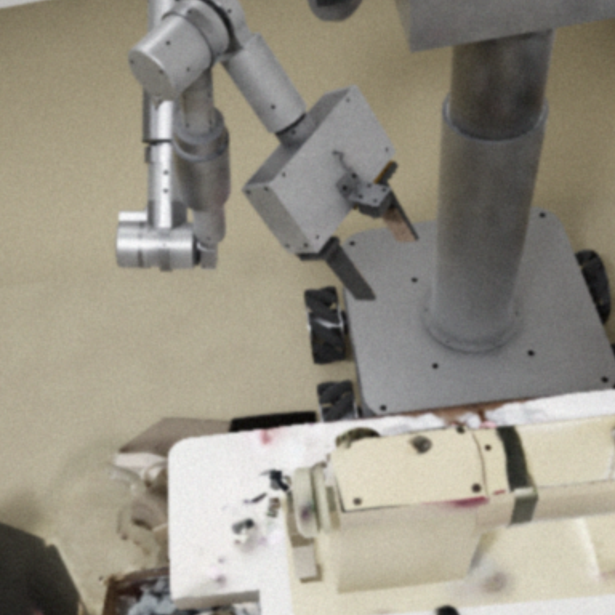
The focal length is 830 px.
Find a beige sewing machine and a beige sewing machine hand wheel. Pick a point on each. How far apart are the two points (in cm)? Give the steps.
Beige sewing machine: at (574, 503), depth ≈ 82.7 cm
Beige sewing machine hand wheel: at (306, 508), depth ≈ 85.7 cm
Gap in the image plane ≈ 26.3 cm
Depth gap = 85.7 − 82.7 = 3.0 cm
Distance = √(gap in the image plane² + depth gap²) = √(26.3² + 3.0²) = 26.5 cm
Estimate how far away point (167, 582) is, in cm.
164.8
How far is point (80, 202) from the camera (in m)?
2.533
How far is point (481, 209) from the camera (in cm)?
134.6
